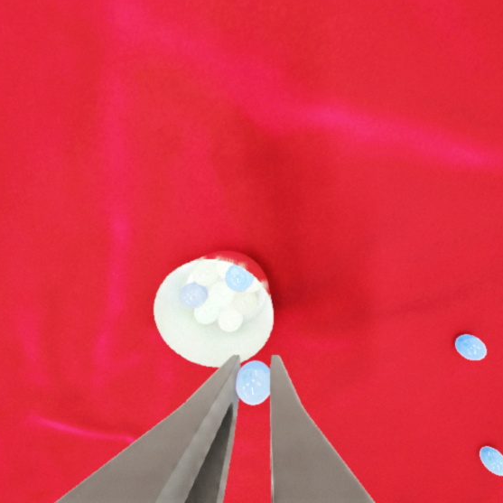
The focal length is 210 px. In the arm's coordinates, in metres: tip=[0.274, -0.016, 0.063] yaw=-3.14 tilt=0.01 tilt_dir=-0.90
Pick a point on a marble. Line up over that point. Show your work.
Marble: pixel (230, 314)
Spot straight below the gripper: (259, 340)
Offset right in the picture ≈ -0.017 m
Offset up in the picture ≈ 0.005 m
Picture right, in the arm's axes = (cos(yaw), sin(yaw)) = (cos(-3.14), sin(-3.14)) = (-1.000, -0.002)
Picture up, in the arm's axes = (-sin(yaw), cos(yaw)) = (0.002, -1.000)
Move = offset right · picture right + offset up · picture up = -0.017 · (-1.000, -0.002) + 0.005 · (0.002, -1.000) = (0.017, -0.005) m
New position = tip + move = (0.274, -0.016) + (0.017, -0.005) = (0.291, -0.021) m
Distance to move = √(0.017² + (-0.005)²) = 0.018 m
Lined up to begin with (within 0.02 m)? 0.018 < 0.02, so yes
